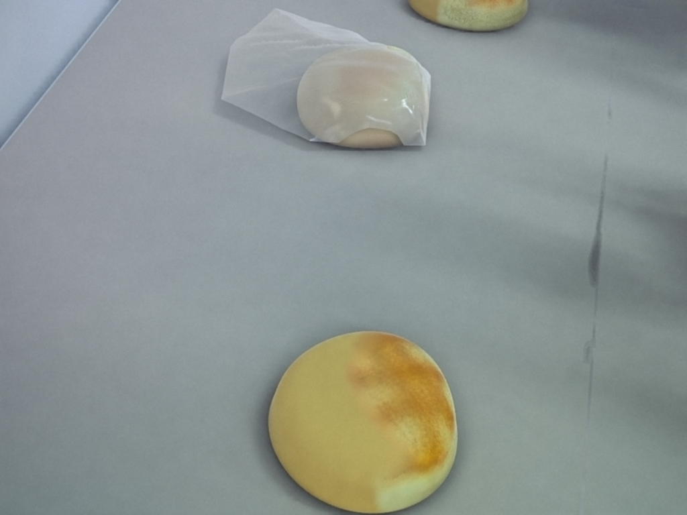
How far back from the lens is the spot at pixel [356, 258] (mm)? Somewhere near 613 mm.
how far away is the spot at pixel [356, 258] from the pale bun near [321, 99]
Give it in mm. It comes to 129 mm.
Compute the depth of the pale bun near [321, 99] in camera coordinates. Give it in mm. Roughly 683 mm from the viewpoint.
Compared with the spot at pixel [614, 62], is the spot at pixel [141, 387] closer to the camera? Yes
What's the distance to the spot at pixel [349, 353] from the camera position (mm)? 512 mm from the camera.
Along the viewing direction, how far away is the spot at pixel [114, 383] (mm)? It's roughly 534 mm from the lens.
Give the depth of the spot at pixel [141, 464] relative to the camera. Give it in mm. Roughly 500 mm.
